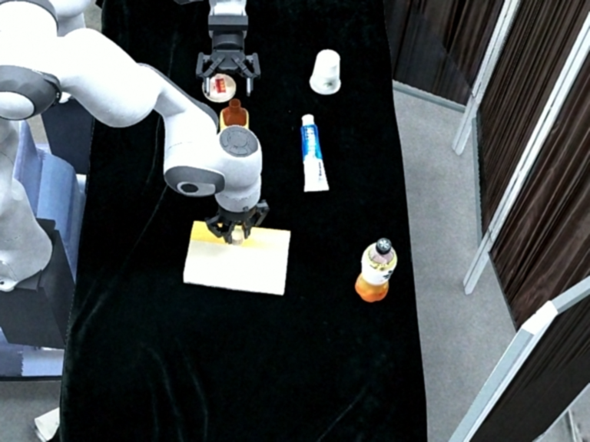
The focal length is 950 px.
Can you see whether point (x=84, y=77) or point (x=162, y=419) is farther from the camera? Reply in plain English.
I'd go with point (x=162, y=419).
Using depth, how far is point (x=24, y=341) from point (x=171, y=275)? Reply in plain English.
It comes to 1.6 feet.
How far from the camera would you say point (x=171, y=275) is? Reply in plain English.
6.6 feet or so.
